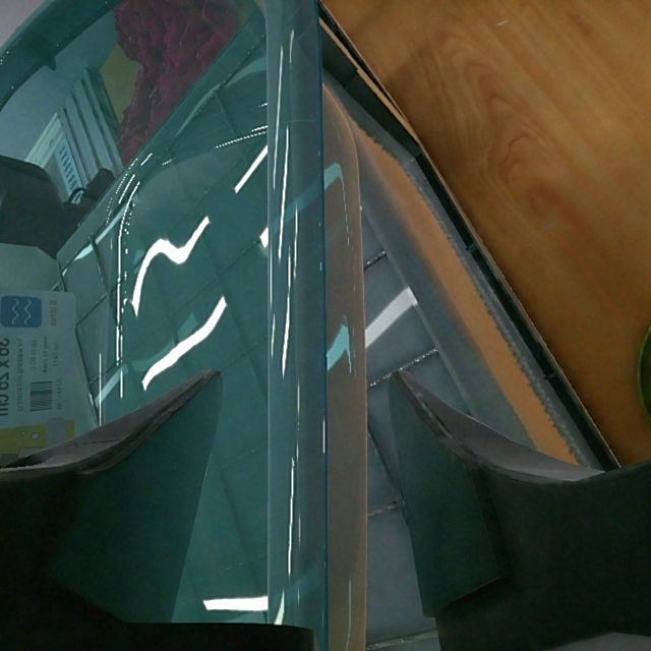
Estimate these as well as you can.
Question: State whether point (403, 220) appears left or right of the gripper.
1. right
2. left
Answer: 1.

Question: left or right for point (426, 346)
1. left
2. right
Answer: 2.

Question: Question for the scene: gripper goes 0.07 m ahead in its facing direction — is point (426, 346) still beyond it?
1. Yes
2. No
Answer: 2.

Question: How far to the side of the end effector does point (469, 192) lie?
1. left 0.12 m
2. right 0.12 m
Answer: 2.

Question: How far to go forward till I'm level with point (469, 192)?
1. 0.11 m
2. 0.22 m
3. 0.06 m
4. 0.44 m
Answer: 2.

